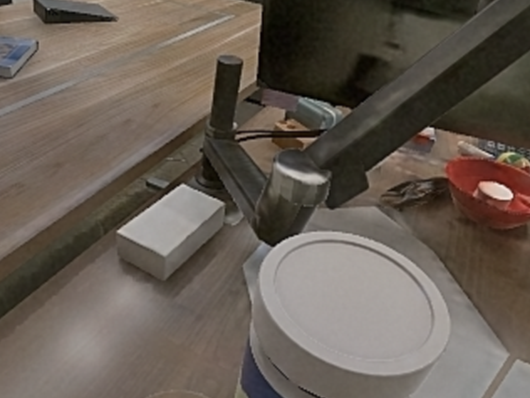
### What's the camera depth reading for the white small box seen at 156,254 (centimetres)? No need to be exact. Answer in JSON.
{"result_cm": 52}

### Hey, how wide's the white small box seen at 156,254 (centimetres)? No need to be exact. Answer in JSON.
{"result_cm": 8}

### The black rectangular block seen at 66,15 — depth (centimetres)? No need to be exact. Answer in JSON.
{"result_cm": 114}

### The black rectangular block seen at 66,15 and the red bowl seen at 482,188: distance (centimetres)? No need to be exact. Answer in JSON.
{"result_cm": 104}

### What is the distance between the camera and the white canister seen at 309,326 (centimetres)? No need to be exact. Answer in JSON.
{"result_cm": 24}

